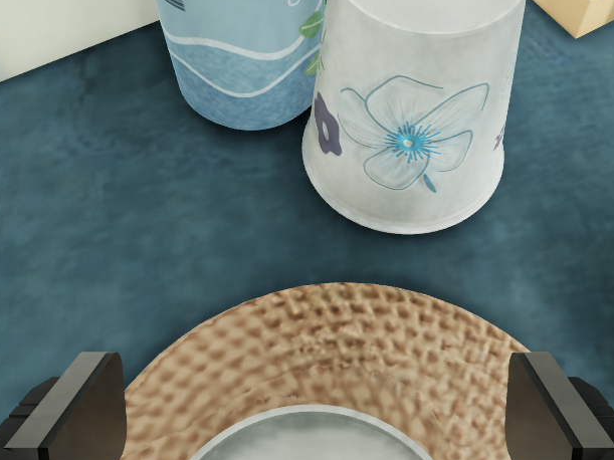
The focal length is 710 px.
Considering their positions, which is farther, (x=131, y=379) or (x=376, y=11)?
(x=131, y=379)

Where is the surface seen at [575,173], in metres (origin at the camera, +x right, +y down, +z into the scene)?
(0.097, -0.020, 0.254)

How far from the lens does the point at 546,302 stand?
0.751 feet

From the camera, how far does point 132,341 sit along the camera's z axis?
8.89 inches

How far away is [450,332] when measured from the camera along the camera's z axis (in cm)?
21.5

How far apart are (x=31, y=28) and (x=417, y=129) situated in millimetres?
156

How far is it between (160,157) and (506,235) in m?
0.126

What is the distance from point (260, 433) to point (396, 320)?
10.1cm

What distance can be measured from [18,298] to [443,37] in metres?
0.156

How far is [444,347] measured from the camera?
21.3 cm

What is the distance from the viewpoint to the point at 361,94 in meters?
0.201

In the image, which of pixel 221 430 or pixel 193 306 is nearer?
pixel 221 430

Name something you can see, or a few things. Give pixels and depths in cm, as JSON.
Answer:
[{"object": "white paper cup", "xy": [412, 106], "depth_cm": 19.7}]

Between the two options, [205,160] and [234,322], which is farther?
[205,160]

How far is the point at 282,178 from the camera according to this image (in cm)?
25.6

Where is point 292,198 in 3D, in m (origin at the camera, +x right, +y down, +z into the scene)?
(-0.005, -0.011, 0.251)

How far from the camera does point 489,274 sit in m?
0.235

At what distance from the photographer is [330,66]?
208 millimetres
